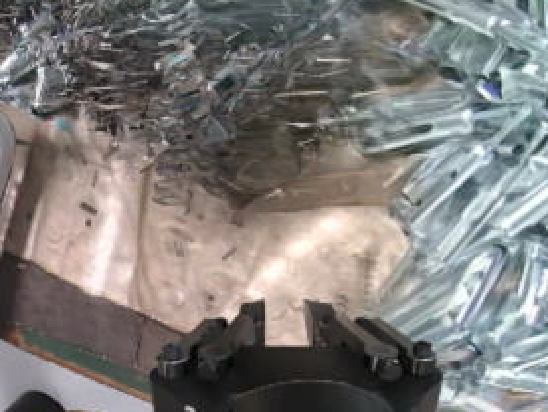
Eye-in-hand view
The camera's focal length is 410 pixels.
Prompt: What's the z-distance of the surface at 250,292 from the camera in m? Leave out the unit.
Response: 0.276

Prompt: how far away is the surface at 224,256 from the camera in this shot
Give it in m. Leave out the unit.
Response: 0.271

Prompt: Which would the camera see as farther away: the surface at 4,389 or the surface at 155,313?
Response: surface at 4,389

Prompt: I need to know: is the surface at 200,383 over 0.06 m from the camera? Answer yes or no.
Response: yes

